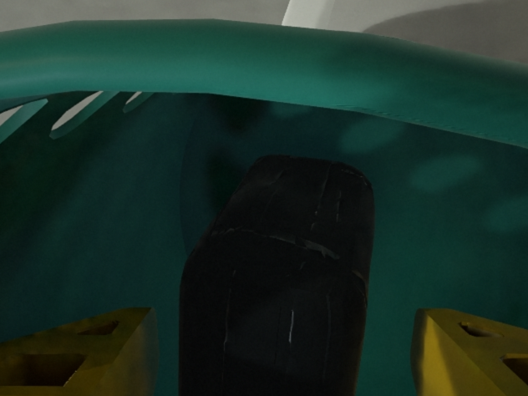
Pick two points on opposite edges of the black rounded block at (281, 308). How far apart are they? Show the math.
Actual span ≈ 2.9 cm
Opposite edges: (178, 299), (366, 317)
Apparent span = √((366 - 178)² + (317 - 299)²) = 189 px
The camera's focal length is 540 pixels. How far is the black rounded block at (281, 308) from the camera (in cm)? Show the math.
Distance from the camera = focal length × actual span / apparent span = 540 × 2.9 / 189 = 8.3 cm
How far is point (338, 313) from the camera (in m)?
0.081
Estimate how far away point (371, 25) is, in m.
0.141
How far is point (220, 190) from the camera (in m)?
0.148
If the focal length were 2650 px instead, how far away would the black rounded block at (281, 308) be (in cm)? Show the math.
Distance from the camera = focal length × actual span / apparent span = 2650 × 2.9 / 189 = 40.7 cm
